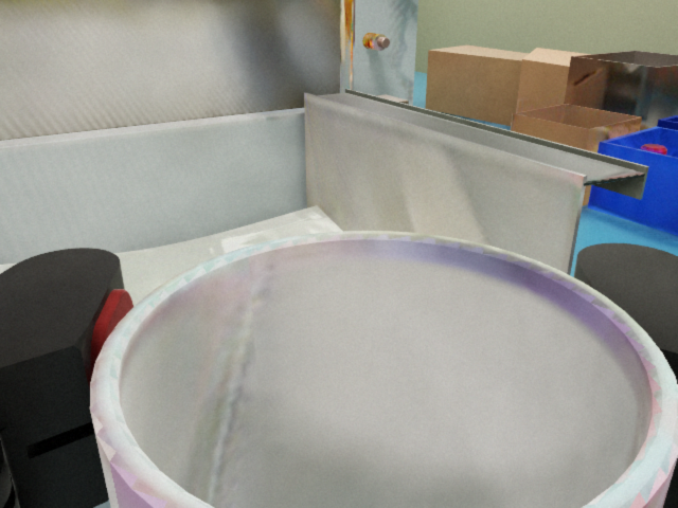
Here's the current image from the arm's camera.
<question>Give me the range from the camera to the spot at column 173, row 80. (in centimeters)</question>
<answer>51.1 cm</answer>
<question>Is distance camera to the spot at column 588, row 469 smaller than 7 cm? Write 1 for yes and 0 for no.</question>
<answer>0</answer>
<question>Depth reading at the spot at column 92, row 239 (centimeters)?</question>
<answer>50.5 cm</answer>
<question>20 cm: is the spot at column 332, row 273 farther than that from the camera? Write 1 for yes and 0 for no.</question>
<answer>0</answer>
